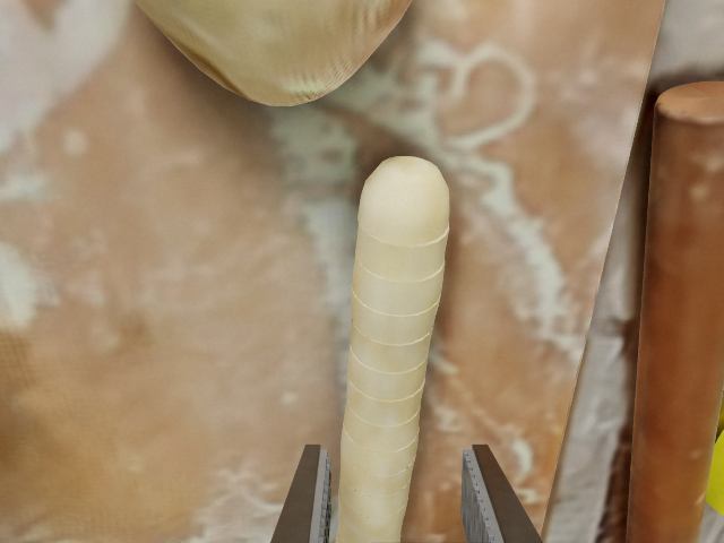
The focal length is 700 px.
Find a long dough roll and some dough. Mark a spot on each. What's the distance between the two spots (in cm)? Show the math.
Long dough roll: at (354, 454), depth ≈ 22.7 cm
Dough: at (375, 510), depth ≈ 23.8 cm
Gap in the image plane ≈ 2.3 cm
Depth gap = 23.8 − 22.7 = 1.1 cm
Distance = √(gap in the image plane² + depth gap²) = √(2.3² + 1.1²) = 2.5 cm
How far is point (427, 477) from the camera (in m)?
0.266
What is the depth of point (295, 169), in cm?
19.2
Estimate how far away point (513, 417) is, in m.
0.252
